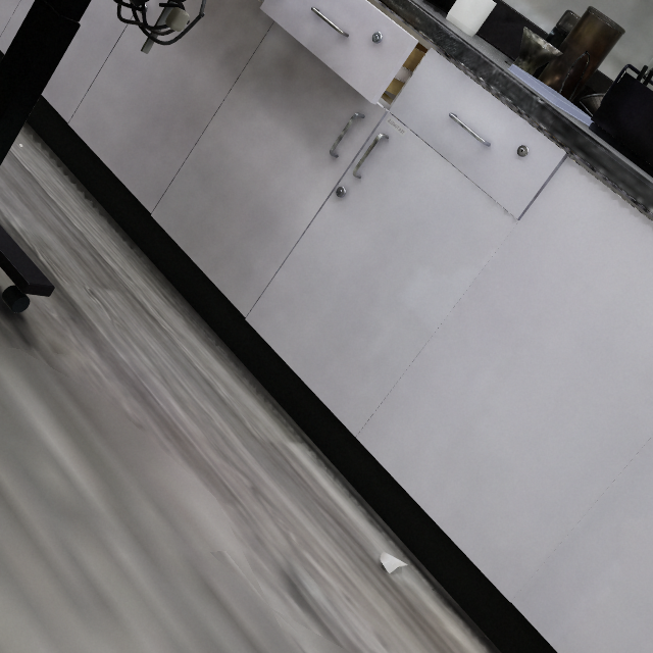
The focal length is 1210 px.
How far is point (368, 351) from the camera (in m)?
2.517
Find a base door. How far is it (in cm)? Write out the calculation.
Pixel: (547, 436)
Endpoints: (457, 303), (636, 454)
Size in the image = √((636 − 457)² + (454 − 303)²) = 234 px
Real size ≈ 46.4 cm
Distance from the camera = focal length × real size / size in the image = 1210 × 46.4 / 234 = 239.9 cm
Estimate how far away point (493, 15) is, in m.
3.100
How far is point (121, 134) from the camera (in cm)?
299.9
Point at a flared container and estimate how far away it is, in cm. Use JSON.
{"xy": [533, 54], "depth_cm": 266.9}
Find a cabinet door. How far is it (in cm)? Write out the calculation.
Pixel: (317, 304)
Endpoints: (296, 374), (453, 166)
Size in the image = √((453 − 296)² + (374 − 166)²) = 261 px
Real size ≈ 55.8 cm
Distance from the camera = focal length × real size / size in the image = 1210 × 55.8 / 261 = 258.7 cm
